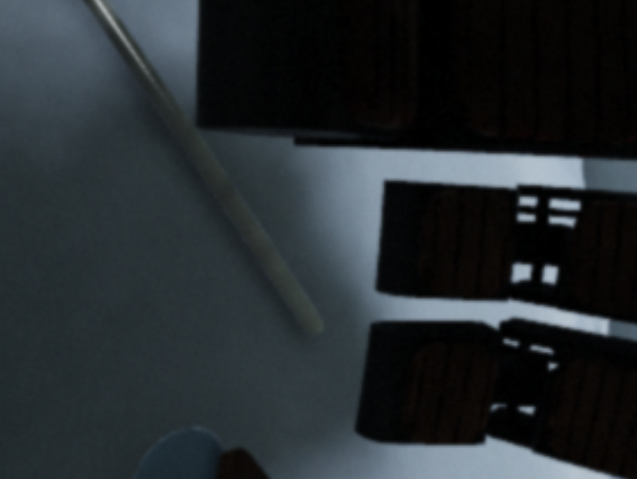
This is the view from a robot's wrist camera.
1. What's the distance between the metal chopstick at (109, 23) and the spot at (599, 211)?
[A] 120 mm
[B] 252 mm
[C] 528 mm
[A] 120 mm
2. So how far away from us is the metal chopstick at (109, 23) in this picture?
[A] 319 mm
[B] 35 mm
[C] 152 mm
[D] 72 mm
[C] 152 mm
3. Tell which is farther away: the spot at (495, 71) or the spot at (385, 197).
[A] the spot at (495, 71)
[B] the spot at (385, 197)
[B] the spot at (385, 197)
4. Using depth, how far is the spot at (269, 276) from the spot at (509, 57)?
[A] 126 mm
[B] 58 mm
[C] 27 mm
[A] 126 mm
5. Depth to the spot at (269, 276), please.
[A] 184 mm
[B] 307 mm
[A] 184 mm
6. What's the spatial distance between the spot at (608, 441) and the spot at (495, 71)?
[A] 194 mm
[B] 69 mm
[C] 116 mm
[B] 69 mm
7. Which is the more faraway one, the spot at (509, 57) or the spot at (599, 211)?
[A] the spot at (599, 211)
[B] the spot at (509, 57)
[A] the spot at (599, 211)
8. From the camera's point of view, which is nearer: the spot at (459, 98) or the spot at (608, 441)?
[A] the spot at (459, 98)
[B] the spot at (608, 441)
[A] the spot at (459, 98)
